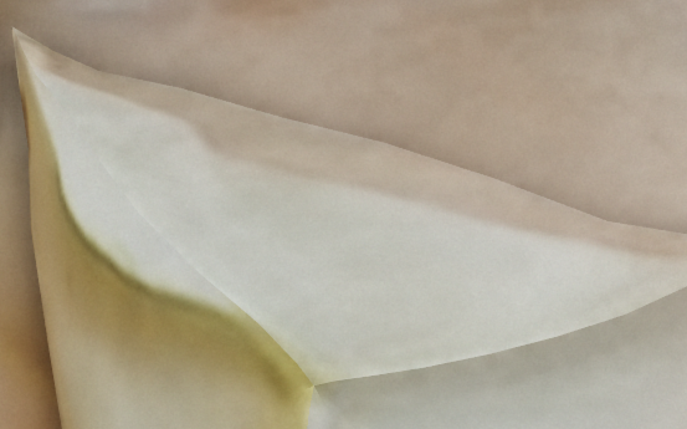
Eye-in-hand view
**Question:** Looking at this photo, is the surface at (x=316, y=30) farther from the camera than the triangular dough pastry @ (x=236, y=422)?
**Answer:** Yes

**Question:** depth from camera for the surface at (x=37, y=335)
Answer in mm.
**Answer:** The surface at (x=37, y=335) sits about 143 millimetres away.

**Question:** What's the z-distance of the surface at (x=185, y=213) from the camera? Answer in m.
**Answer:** It's 0.127 metres away.

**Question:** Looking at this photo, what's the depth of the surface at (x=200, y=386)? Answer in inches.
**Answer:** Maybe 4.6 inches.

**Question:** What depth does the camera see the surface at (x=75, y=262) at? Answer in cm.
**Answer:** Estimated at 13.1 centimetres.

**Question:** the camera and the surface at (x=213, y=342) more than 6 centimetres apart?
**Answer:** Yes

